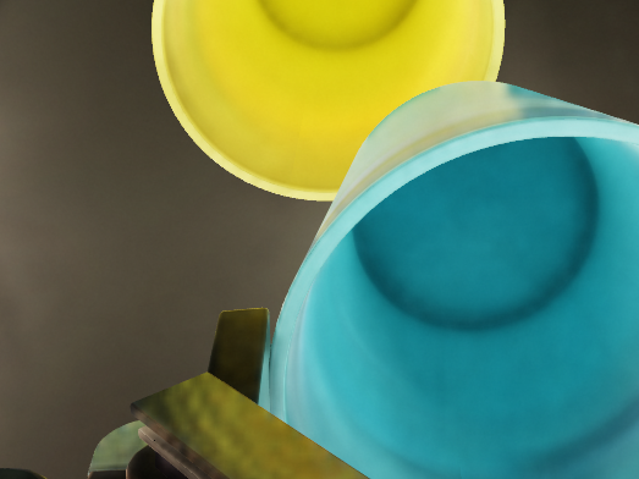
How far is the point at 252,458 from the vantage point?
3.96 inches

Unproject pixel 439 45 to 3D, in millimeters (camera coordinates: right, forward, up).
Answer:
(31, 284, 50)

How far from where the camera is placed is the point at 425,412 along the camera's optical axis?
206 millimetres

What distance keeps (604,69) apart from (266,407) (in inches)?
10.01

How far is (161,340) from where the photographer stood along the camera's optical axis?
416 millimetres

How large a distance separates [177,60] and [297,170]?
39mm

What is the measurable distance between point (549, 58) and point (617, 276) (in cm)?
16.6

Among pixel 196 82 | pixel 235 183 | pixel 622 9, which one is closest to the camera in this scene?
pixel 196 82

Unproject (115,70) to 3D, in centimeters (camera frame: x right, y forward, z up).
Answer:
(-6.9, 37.1, 5.7)

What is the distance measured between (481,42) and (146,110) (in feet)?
0.52

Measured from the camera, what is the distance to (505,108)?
0.516 ft

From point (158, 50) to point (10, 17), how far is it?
141 millimetres

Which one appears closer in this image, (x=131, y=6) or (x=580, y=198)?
(x=580, y=198)

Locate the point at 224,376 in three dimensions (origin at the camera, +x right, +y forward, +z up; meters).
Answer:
(-0.012, 0.138, -0.017)

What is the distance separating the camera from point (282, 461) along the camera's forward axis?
10.0cm

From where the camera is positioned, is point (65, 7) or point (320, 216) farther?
point (320, 216)

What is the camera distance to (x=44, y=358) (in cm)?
42.1

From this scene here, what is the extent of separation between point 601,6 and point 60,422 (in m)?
0.26

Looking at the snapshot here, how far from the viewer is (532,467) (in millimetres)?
194

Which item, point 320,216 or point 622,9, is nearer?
point 622,9

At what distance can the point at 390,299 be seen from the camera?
0.23m

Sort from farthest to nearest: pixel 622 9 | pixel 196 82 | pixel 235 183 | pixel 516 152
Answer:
pixel 235 183, pixel 622 9, pixel 196 82, pixel 516 152

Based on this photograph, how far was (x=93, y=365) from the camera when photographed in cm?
42.2
